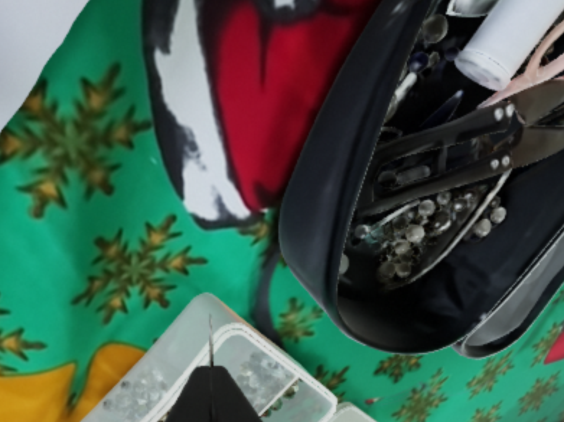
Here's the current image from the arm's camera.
How far away is the black thread snips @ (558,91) from the hand's fingertips? Roughly 171 mm
Q: how far are the fingertips from the pink-handled small scissors @ (532,72)? Roughly 160 mm
